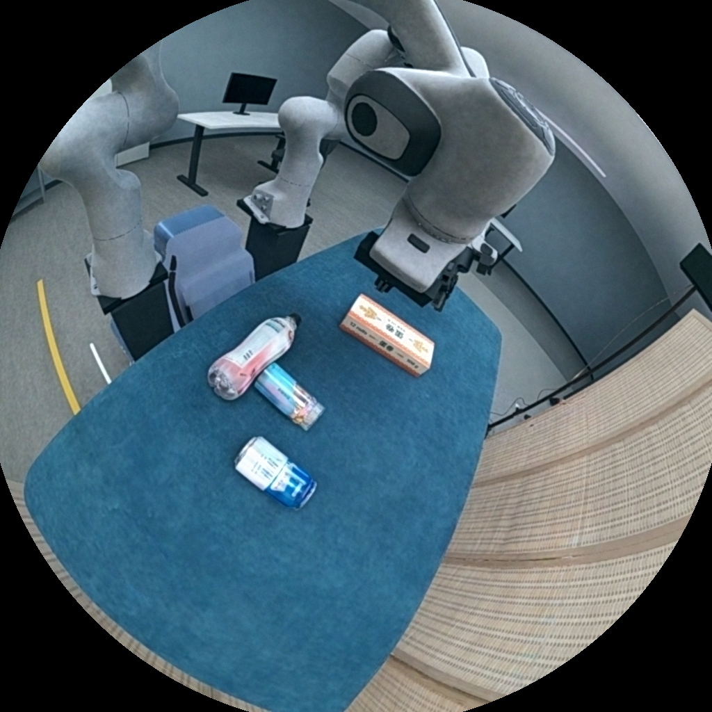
pixel (x=528, y=488) observed depth: 844 mm
nearest pick (the orange snack box at (x=389, y=327), the plastic bottle at (x=263, y=338)): the plastic bottle
nearer the camera, the clear plastic jar at (x=280, y=384) or pixel (x=350, y=311): the clear plastic jar at (x=280, y=384)
measured depth of pixel (x=98, y=278): 299 mm
camera-to-pixel (x=299, y=110) distance: 364 mm
